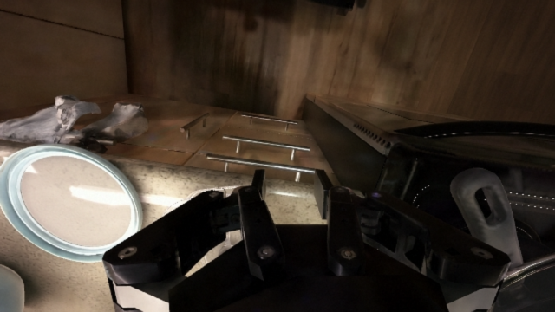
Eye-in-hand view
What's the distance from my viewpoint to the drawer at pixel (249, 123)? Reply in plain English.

The camera depth at the drawer at pixel (249, 123) is 81.2 cm.

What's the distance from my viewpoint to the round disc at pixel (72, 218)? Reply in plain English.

The camera depth at the round disc at pixel (72, 218) is 32.4 cm.

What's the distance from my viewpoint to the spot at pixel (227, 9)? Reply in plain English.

The camera depth at the spot at pixel (227, 9) is 96.9 cm.

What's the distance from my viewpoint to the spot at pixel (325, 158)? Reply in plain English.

The camera depth at the spot at pixel (325, 158) is 57.6 cm.

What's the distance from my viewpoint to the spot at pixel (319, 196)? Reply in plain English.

The camera depth at the spot at pixel (319, 196) is 14.6 cm.

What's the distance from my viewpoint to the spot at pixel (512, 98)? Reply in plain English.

The camera depth at the spot at pixel (512, 98) is 111.1 cm.

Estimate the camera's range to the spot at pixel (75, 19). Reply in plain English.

The spot at pixel (75, 19) is at a depth of 68.8 cm.

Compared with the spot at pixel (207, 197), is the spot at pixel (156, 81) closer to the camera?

No.

